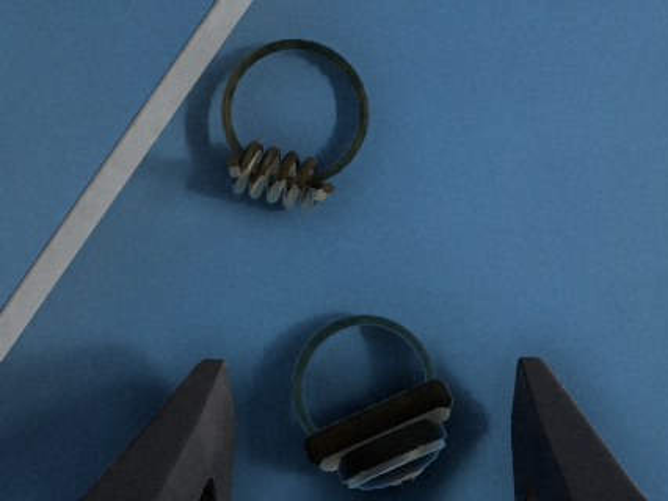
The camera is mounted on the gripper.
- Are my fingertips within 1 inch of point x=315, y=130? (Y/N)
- N.
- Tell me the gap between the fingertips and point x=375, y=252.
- 0.7 inches.
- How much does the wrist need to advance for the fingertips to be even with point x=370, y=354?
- 0.3 inches.
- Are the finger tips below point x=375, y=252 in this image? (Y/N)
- Y.
